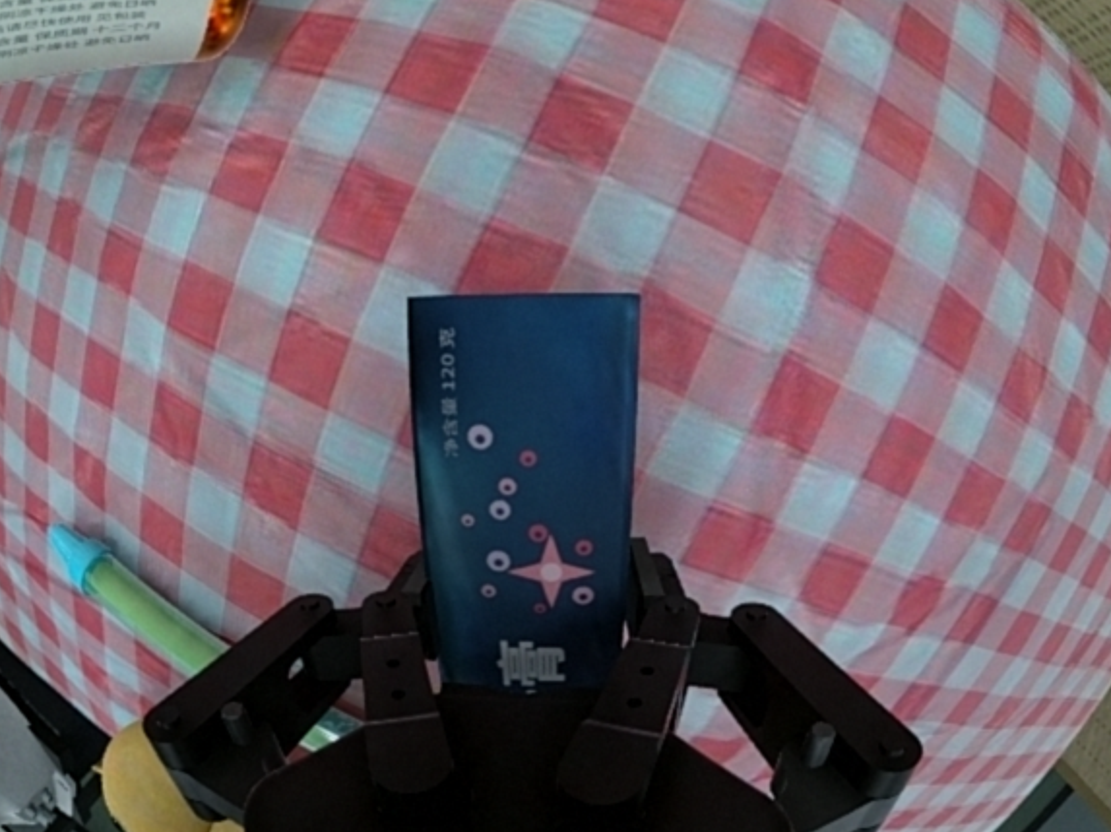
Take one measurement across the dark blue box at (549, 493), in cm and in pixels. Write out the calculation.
Physical size: about 5.2 cm
Edges: (416, 493), (633, 493)
Size in the image = 633 - 416 = 217 px
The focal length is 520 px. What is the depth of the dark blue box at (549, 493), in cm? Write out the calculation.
Depth = focal length * physical size / size in the image = 520 * 5.2 / 217 = 12.5 cm
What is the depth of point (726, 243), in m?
0.18
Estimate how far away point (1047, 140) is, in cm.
16.9
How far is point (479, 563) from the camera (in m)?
0.12
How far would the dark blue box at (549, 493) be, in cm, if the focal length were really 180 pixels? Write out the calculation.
Depth = focal length * physical size / size in the image = 180 * 5.2 / 217 = 4.3 cm
